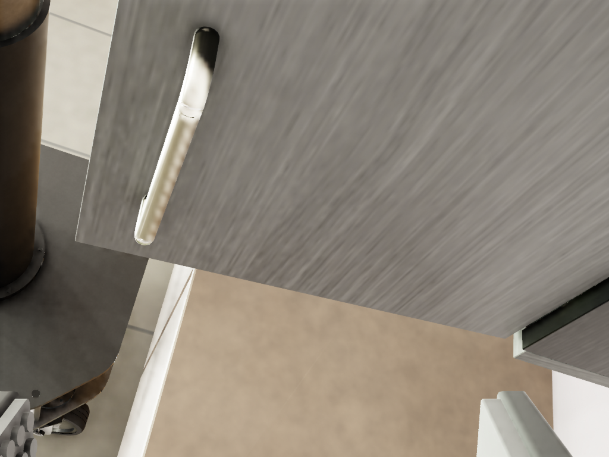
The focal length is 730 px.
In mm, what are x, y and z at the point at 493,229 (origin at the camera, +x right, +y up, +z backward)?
(101, -1, -388)

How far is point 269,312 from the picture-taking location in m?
0.864

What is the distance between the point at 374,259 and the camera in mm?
425

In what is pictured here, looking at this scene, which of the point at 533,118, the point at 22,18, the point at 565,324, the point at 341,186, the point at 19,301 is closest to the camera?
the point at 533,118

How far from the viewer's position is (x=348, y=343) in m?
0.881

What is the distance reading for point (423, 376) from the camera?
89.4 centimetres

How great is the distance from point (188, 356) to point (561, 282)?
48.0 cm

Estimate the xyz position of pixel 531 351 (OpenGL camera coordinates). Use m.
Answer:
(0.155, -0.084, -0.493)

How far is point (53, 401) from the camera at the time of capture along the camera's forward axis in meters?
1.242

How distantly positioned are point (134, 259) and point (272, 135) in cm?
98.8

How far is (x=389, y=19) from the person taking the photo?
268 mm

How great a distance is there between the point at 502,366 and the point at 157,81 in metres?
0.750

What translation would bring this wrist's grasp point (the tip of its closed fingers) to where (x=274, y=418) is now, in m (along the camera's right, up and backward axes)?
(-0.026, -0.176, -0.672)

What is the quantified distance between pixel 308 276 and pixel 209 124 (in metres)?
0.150

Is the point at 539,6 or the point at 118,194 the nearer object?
the point at 539,6

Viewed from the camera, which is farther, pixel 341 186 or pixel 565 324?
pixel 565 324

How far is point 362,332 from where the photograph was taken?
89.5cm

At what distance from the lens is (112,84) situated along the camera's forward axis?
12.21 inches

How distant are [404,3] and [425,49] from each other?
24 mm

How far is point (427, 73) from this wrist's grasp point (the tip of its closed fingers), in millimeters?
193

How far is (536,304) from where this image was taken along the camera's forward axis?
18.09 inches

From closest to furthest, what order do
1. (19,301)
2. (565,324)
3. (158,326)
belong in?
1. (565,324)
2. (19,301)
3. (158,326)

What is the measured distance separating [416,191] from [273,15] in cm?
12.9

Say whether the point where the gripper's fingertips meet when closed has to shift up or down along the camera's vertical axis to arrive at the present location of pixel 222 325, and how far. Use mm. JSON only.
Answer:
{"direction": "down", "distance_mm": 78}

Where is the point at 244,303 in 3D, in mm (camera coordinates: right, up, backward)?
(-71, -89, -859)

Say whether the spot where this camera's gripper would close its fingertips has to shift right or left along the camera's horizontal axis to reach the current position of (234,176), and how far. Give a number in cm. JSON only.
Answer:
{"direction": "left", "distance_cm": 2.8}

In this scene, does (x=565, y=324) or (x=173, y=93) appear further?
(x=565, y=324)
